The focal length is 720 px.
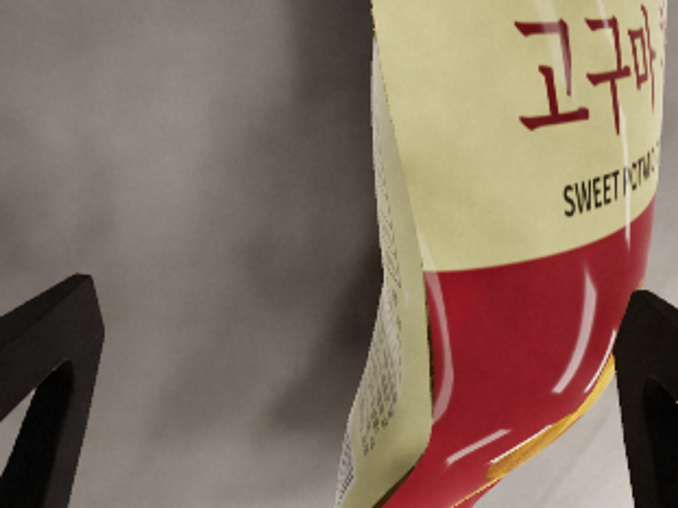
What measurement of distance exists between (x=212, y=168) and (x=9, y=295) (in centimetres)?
4.7

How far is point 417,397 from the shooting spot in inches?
5.75

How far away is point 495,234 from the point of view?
0.129 m

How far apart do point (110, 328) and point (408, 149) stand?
0.242 ft

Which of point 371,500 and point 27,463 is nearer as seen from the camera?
point 27,463

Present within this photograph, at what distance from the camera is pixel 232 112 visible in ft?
0.450

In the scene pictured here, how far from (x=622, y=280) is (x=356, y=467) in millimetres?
77

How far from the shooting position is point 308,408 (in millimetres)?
213

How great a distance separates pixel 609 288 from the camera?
147mm

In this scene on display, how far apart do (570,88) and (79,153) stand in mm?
90

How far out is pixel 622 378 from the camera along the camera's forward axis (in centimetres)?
11.3

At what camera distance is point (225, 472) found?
0.662ft

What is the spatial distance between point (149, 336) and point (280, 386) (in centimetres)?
5.3

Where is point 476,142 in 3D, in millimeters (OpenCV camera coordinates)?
(23, -19, 120)

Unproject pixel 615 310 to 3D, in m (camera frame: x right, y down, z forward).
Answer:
(0.061, 0.014, 0.150)

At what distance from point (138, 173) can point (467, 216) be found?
6.1 cm

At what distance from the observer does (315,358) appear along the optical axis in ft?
0.659

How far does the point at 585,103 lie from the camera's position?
0.130 m

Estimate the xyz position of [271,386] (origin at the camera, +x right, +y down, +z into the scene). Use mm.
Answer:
(-18, 37, 194)
